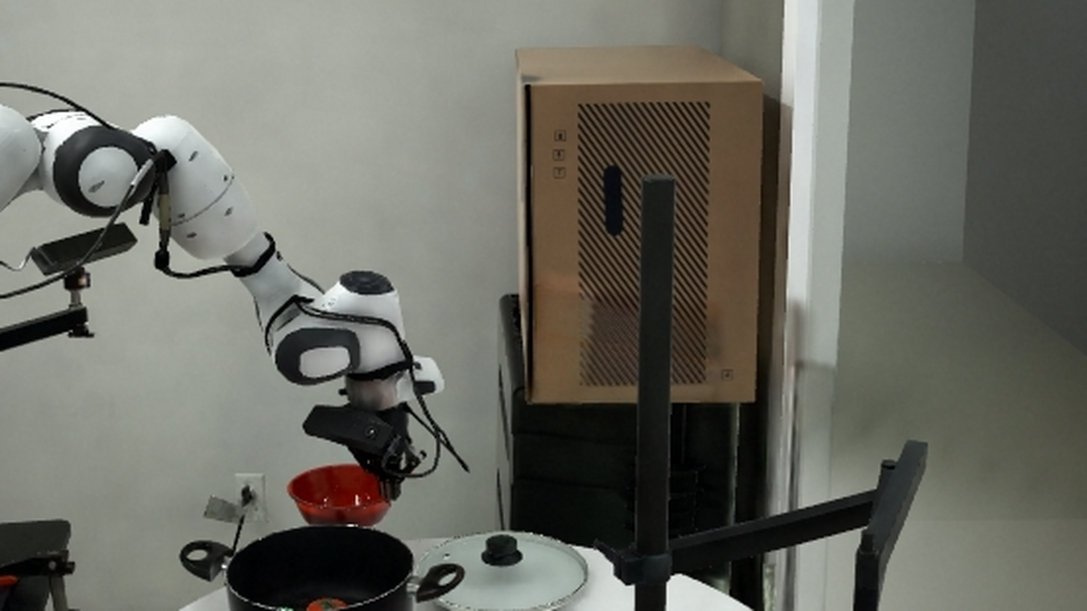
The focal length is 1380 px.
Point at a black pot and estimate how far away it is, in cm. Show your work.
Pixel: (256, 578)
Endpoints: (185, 567), (463, 567)
Apparent size = 463 - 185 = 278 px
Physical size ~ 36.4 cm
Depth = focal length * physical size / apparent size = 1380 * 36.4 / 278 = 180.7 cm
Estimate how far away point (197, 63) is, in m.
2.713
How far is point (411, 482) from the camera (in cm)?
291.9
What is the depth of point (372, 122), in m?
2.733
